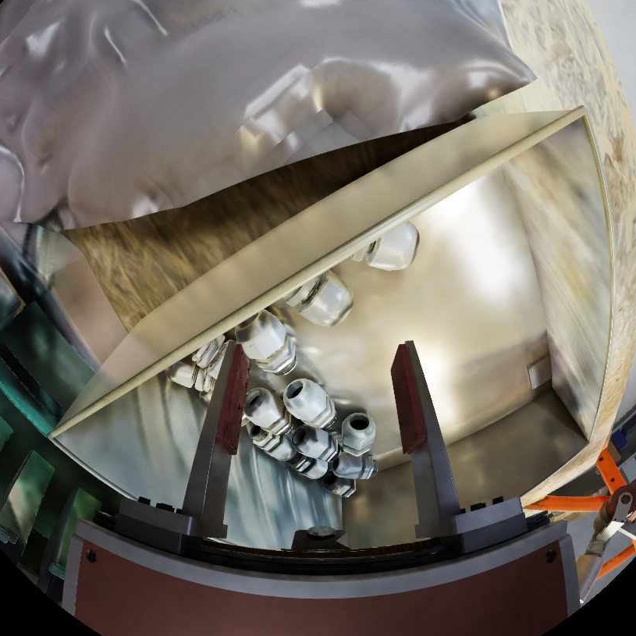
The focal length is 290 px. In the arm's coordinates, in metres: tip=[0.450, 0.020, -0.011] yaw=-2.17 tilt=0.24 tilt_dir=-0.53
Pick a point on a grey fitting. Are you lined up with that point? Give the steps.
Grey fitting: pixel (353, 439)
Going straight down, the gripper lands at: (322, 310)
Offset right in the picture ≈ 0.026 m
Offset up in the picture ≈ -0.134 m
Picture right, in the arm's axes = (cos(yaw), sin(yaw)) = (cos(-2.17), sin(-2.17)) = (-0.564, -0.826)
Picture up, in the arm's axes = (-sin(yaw), cos(yaw)) = (0.826, -0.564)
Move = offset right * picture right + offset up * picture up = 0.026 * (-0.564, -0.826) + (-0.134) * (0.826, -0.564) = (-0.125, 0.054) m
Target = tip + move = (0.450, 0.020) + (-0.125, 0.054) = (0.325, 0.074) m
Distance to move = sqrt((-0.125)^2 + 0.054^2) = 0.136 m
Lined up (within 0.02 m)? 0.136 >= 0.02, so no
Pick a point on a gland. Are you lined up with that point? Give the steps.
Gland: pixel (320, 438)
Going straight down, the gripper lands at: (322, 310)
Offset right in the picture ≈ -0.002 m
Offset up in the picture ≈ -0.146 m
Picture right, in the arm's axes = (cos(yaw), sin(yaw)) = (cos(-2.17), sin(-2.17)) = (-0.564, -0.826)
Picture up, in the arm's axes = (-sin(yaw), cos(yaw)) = (0.826, -0.564)
Move = offset right * picture right + offset up * picture up = -0.002 * (-0.564, -0.826) + (-0.146) * (0.826, -0.564) = (-0.119, 0.084) m
Target = tip + move = (0.450, 0.020) + (-0.119, 0.084) = (0.331, 0.104) m
Distance to move = sqrt((-0.119)^2 + 0.084^2) = 0.146 m
Lined up (within 0.02 m)? 0.146 >= 0.02, so no
